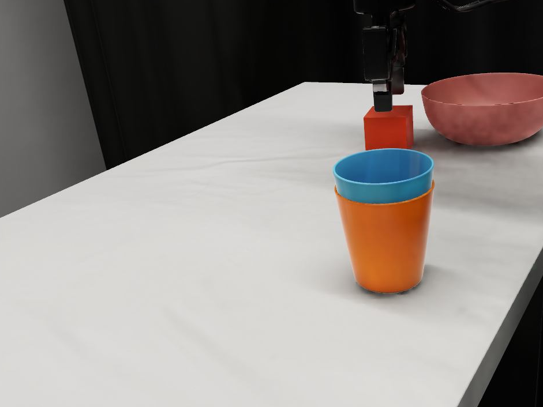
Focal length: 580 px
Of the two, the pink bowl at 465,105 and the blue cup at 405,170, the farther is the pink bowl.
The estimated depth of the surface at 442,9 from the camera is 120 centimeters.
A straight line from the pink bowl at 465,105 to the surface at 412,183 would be 33 centimeters long.
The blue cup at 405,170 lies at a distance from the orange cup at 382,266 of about 9 centimeters.
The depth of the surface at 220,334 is 45 centimeters.
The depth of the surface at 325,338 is 43 centimeters.
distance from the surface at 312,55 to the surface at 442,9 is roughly 35 centimeters
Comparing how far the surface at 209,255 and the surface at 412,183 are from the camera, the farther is the surface at 209,255.
